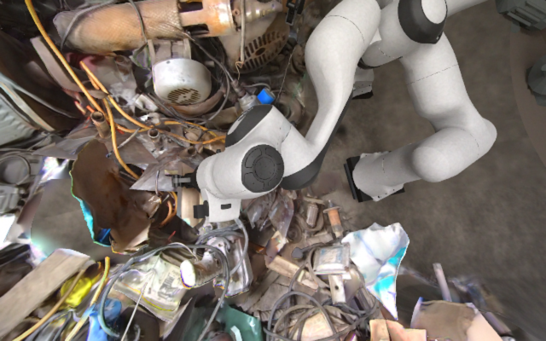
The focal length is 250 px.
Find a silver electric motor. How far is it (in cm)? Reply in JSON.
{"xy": [177, 56], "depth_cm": 63.1}
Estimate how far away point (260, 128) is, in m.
0.393
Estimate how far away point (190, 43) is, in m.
0.621
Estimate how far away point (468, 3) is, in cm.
62.9
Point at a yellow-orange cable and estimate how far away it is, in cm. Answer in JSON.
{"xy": [78, 82], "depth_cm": 56.0}
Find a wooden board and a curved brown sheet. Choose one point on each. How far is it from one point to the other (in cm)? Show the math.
Wooden board: at (57, 260), depth: about 54.4 cm
Curved brown sheet: at (101, 179), depth: about 55.0 cm
Gap across the image: about 19.9 cm
Depth gap = 55.0 - 54.4 = 0.6 cm
Distance = sqrt(gap across the image^2 + depth gap^2) = sqrt(19.9^2 + 0.6^2) = 19.9 cm
